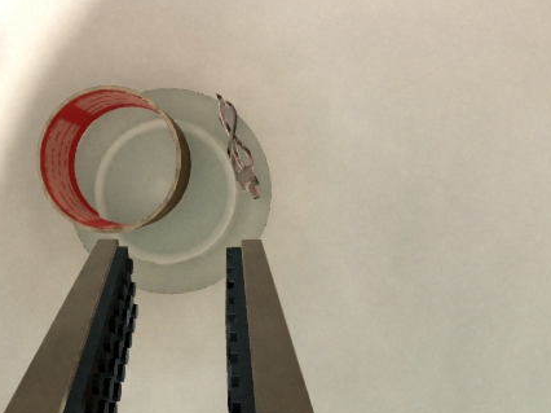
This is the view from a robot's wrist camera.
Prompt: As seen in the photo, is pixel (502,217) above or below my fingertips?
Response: above

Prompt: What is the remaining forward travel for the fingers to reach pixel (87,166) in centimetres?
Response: 20.2

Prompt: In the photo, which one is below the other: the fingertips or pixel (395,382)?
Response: pixel (395,382)

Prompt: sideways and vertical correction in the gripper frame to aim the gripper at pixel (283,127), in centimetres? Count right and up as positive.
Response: +4.5, -2.5

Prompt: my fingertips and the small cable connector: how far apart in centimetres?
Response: 19.5

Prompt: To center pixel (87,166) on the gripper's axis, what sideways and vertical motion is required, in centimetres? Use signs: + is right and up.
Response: -7.7, -6.5

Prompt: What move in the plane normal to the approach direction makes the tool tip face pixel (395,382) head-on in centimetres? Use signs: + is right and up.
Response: +6.2, -5.3

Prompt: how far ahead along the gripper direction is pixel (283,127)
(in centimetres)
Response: 16.5

